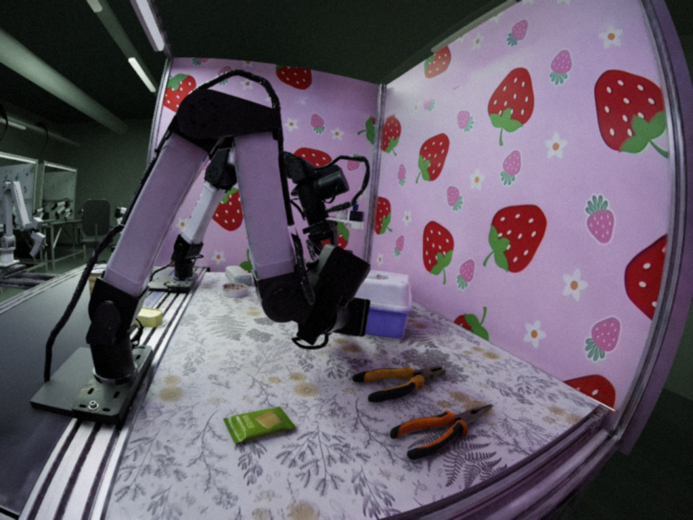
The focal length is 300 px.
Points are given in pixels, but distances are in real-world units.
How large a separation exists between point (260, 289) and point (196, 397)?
0.612 ft

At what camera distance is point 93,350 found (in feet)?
0.925

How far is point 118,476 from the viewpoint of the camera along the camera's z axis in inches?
7.11

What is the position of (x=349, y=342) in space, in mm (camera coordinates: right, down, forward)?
(6, 173, 617)

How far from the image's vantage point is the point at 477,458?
27.9 centimetres

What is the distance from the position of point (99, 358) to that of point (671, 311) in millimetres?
847

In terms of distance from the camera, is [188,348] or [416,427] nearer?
[416,427]

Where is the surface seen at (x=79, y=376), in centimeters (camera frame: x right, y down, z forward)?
(-39.4, 17.1, 29.4)

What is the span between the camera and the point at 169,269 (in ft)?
3.524

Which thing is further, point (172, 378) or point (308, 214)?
point (308, 214)

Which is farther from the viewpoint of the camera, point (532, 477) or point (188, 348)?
point (188, 348)

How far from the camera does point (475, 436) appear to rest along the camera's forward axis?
321 millimetres

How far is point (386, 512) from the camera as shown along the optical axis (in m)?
0.209

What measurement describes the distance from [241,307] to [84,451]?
22.61 inches

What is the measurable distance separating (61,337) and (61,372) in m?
0.173

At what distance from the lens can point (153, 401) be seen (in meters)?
0.319

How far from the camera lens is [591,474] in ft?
0.858
